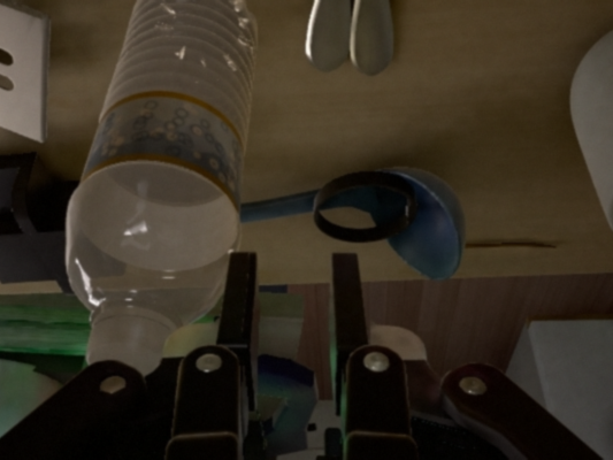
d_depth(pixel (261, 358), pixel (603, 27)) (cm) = 37
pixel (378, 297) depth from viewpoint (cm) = 213
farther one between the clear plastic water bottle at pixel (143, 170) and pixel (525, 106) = pixel (525, 106)
